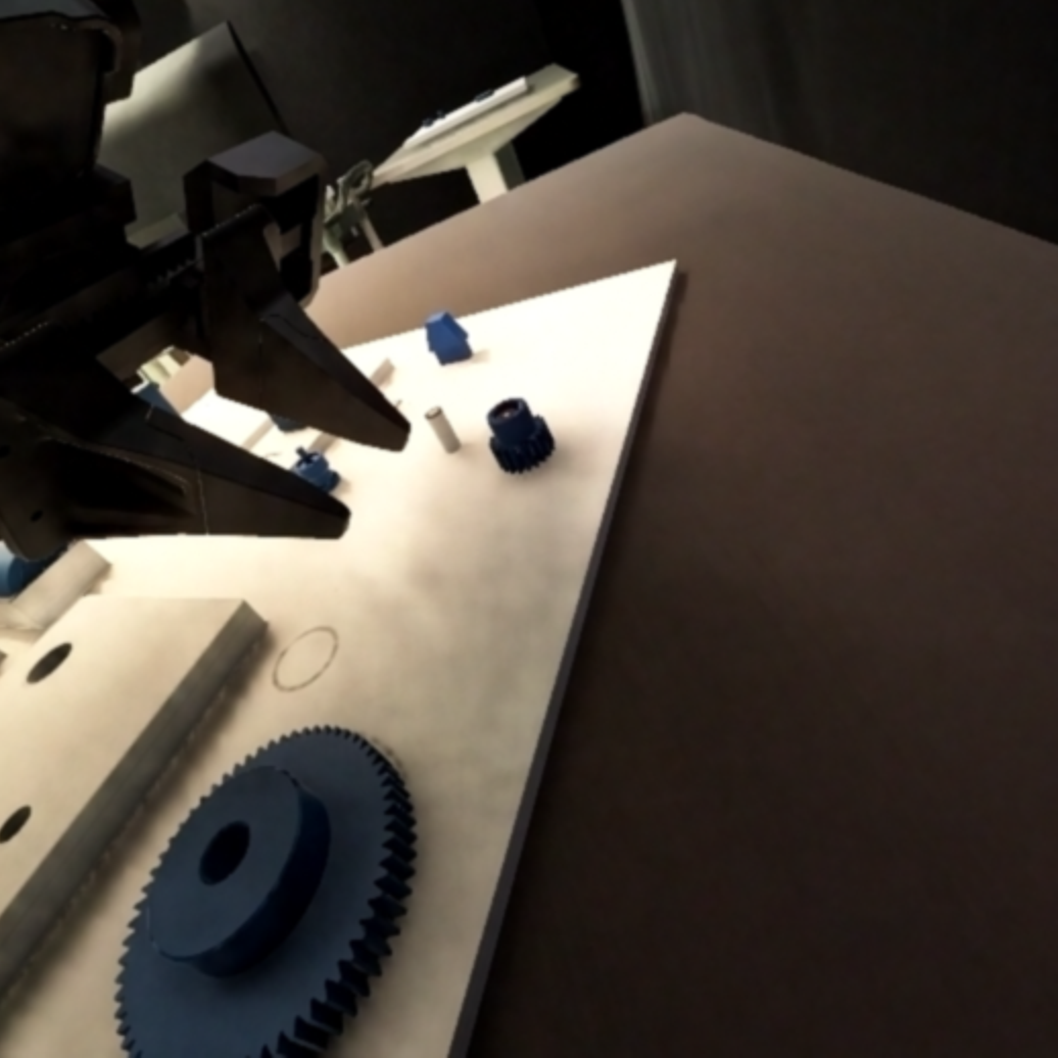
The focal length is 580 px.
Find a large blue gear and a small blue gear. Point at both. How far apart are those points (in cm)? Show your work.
Large blue gear: at (250, 860), depth ~ 11.0 cm
Small blue gear: at (525, 440), depth ~ 20.6 cm
Difference in the image plane ~ 10.1 cm
Depth difference = 20.6 - 11.0 = 9.6 cm
Straight-line distance = sqrt(difference in the image plane**2 + depth difference**2) = sqrt(10.1**2 + 9.6**2) = 13.9 cm
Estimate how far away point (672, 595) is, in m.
0.151
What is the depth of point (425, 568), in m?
0.190
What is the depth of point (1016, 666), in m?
0.108
